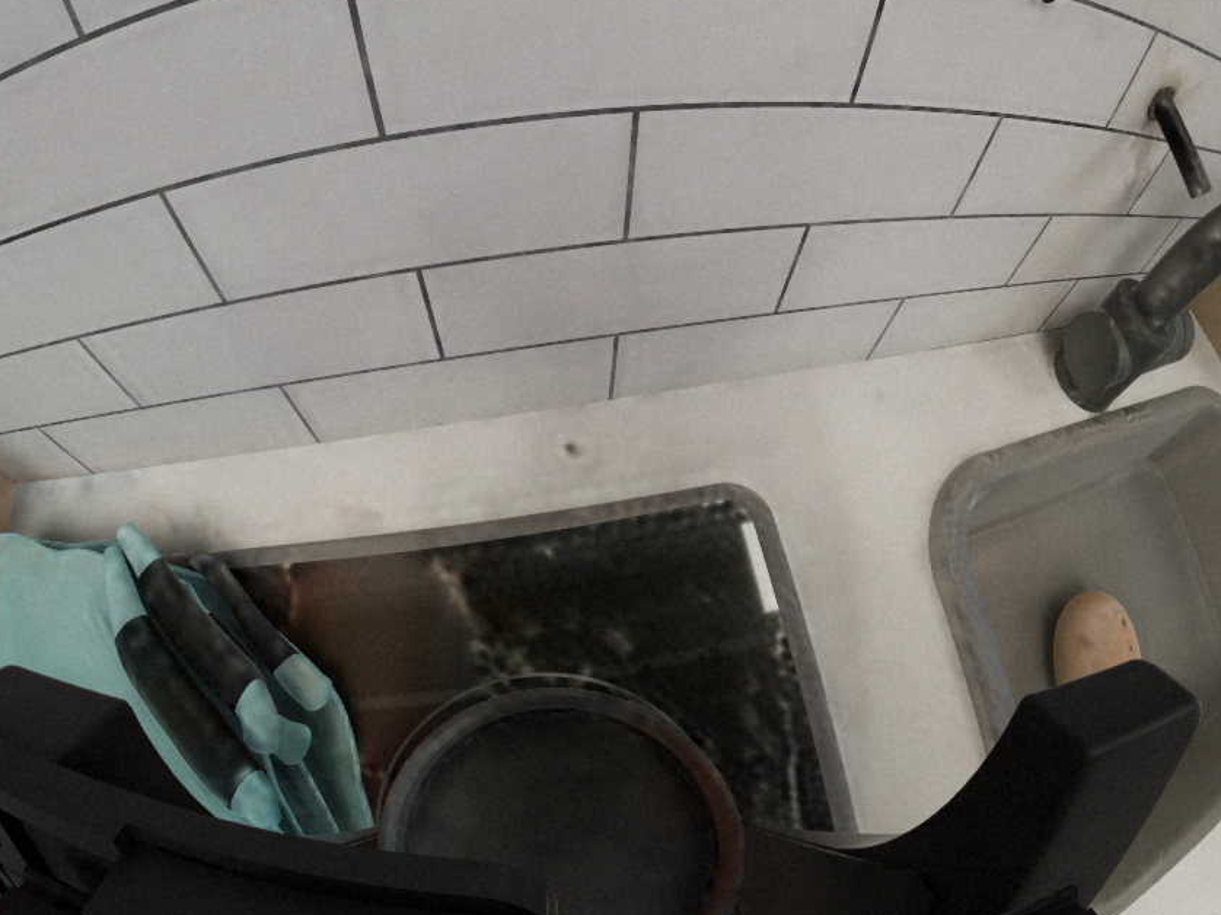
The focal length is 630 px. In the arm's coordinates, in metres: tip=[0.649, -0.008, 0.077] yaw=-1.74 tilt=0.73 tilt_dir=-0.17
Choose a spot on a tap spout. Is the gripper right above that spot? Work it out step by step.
Tap spout: pixel (1176, 279)
Going straight down, the gripper lands at: (574, 835)
Error right in the image ≈ 0.214 m
Error up in the image ≈ 0.135 m
Image right, in the arm's axes = (cos(yaw), sin(yaw)) = (cos(-1.74), sin(-1.74)) = (-0.168, -0.986)
Image up, in the arm's axes = (-sin(yaw), cos(yaw)) = (0.986, -0.168)
Move = error right × image right + error up × image up = 0.214 × (-0.168, -0.986) + 0.135 × (0.986, -0.168) = (0.097, -0.234) m
New position = tip + move = (0.649, -0.008) + (0.097, -0.234) = (0.746, -0.242) m
Distance to move = √(0.097² + (-0.234)²) = 0.253 m
Lined up (within 0.02 m)? 0.253 ≥ 0.02, so no
